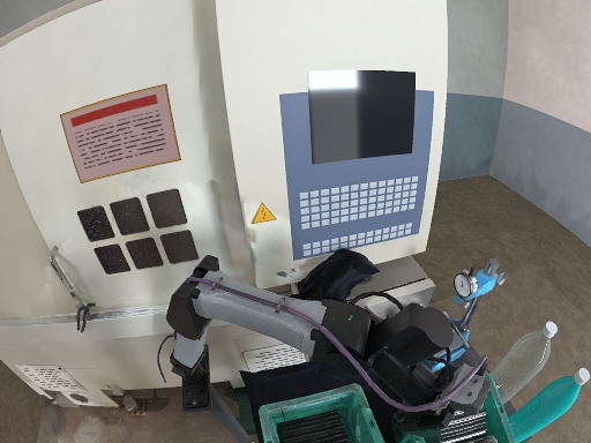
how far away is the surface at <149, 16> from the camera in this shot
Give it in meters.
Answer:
0.413m
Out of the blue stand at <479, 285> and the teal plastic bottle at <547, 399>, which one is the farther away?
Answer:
the blue stand
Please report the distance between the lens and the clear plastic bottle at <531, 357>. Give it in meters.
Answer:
0.403m
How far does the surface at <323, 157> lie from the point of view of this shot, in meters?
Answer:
0.526m
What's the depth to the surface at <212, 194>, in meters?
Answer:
0.649m
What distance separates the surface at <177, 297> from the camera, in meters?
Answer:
0.367m
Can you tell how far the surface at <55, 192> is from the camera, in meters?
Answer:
0.533m
